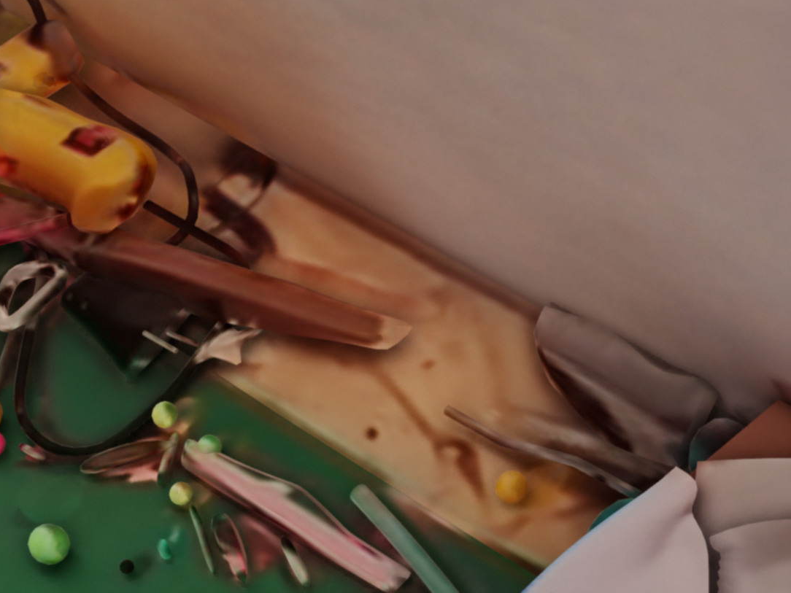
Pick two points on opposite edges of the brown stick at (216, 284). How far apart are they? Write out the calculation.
Real size ~ 2.2 cm
Endpoints: (206, 318), (224, 261)
Size in pixels = sqrt((224 - 206)**2 + (318 - 261)**2) = 60 px
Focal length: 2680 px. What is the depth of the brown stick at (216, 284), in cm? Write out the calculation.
Depth = focal length * real size / size in pixels = 2680 * 2.2 / 60 = 98.3 cm
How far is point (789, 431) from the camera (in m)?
0.81
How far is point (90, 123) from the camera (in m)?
0.96
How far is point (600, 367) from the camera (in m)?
0.86
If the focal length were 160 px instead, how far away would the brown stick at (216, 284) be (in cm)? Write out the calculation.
Depth = focal length * real size / size in pixels = 160 * 2.2 / 60 = 5.9 cm
